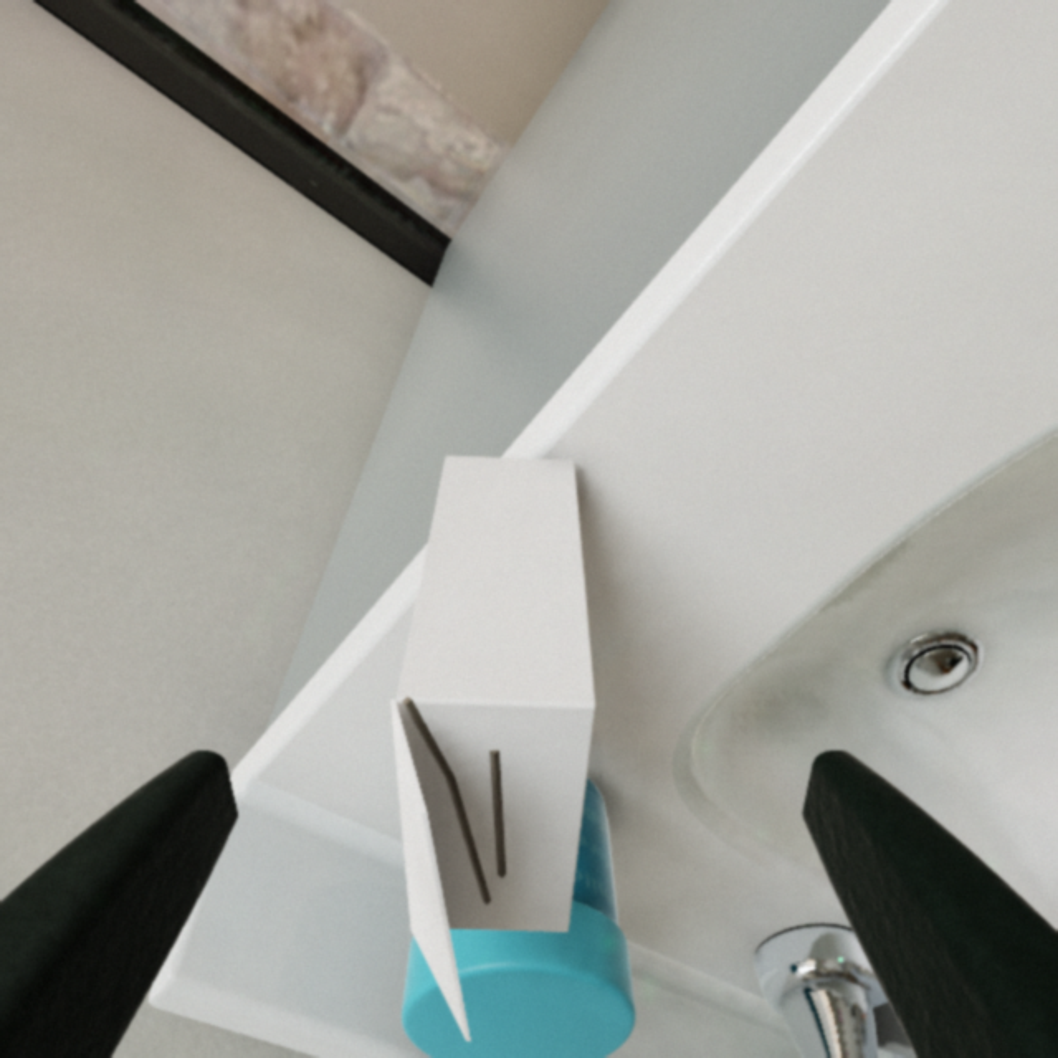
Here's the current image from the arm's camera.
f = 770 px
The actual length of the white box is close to 4.3 inches.
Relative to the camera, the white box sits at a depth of 6.5 inches.
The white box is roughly 1.4 inches across.
